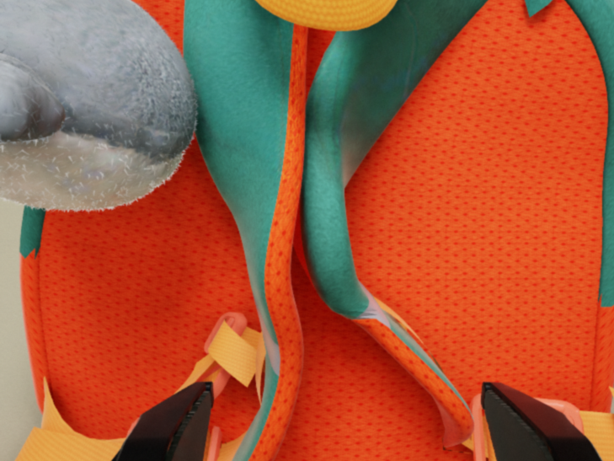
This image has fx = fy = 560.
Which direction, left or right, aligns the end effector with the point at [114, 318]?
Answer: left
Okay so which is closer to the fingers, the point at [35, 203] or the point at [139, 370]?
Answer: the point at [35, 203]
if the hand moves 40 millimetres straight ahead, does it still fall short of the point at [114, 318]
(yes/no)
Answer: yes
